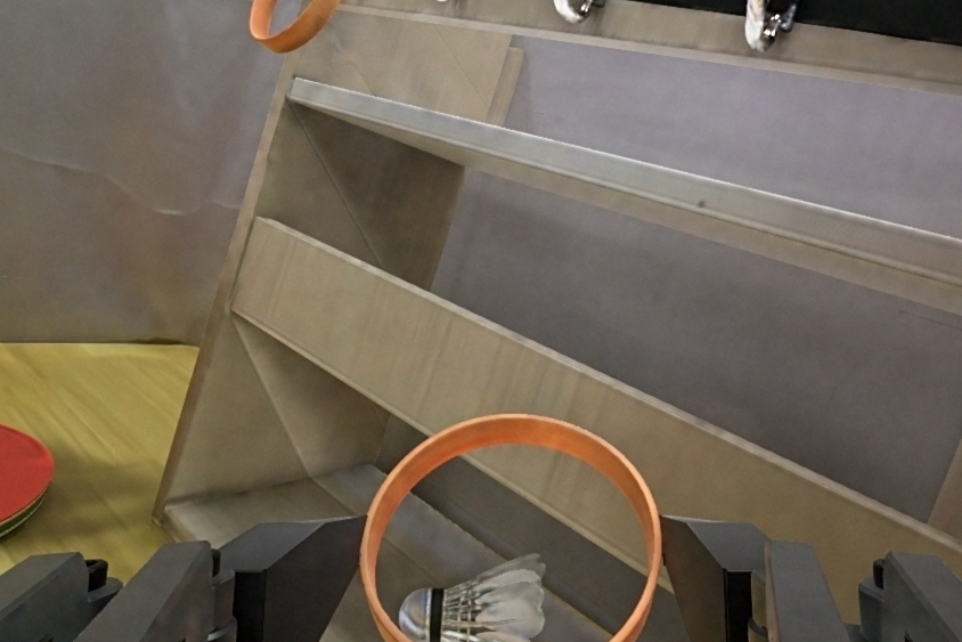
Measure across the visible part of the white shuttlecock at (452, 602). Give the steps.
Real span ≈ 7.9 cm
Edge pixels: (403, 602), (542, 602)
Span in pixels = 542 − 403 = 139 px
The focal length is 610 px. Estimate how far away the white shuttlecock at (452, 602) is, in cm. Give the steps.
Distance = focal length × real span / span in pixels = 610 × 7.9 / 139 = 34.7 cm
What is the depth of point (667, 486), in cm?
22.4
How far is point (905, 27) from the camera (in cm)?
20.0
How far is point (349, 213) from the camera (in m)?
0.429
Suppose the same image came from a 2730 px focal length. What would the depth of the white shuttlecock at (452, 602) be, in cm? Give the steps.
Distance = focal length × real span / span in pixels = 2730 × 7.9 / 139 = 155.2 cm
